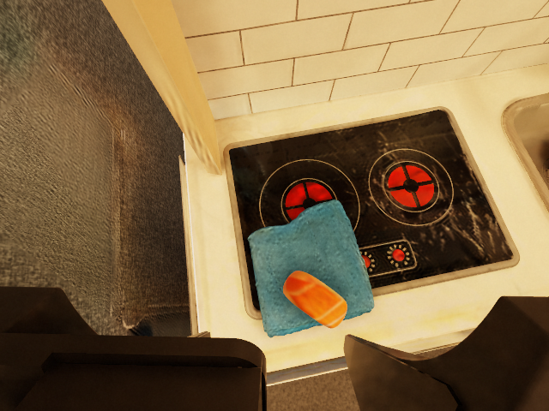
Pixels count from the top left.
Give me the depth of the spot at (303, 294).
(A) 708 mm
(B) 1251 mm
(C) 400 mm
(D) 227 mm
D
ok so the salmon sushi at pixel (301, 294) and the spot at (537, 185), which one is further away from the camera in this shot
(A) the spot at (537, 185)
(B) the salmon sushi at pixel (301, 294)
A
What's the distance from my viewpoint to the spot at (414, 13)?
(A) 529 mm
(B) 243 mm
B
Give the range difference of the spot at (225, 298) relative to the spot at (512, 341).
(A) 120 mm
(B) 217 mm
B
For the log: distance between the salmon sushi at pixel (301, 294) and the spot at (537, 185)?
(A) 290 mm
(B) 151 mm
A
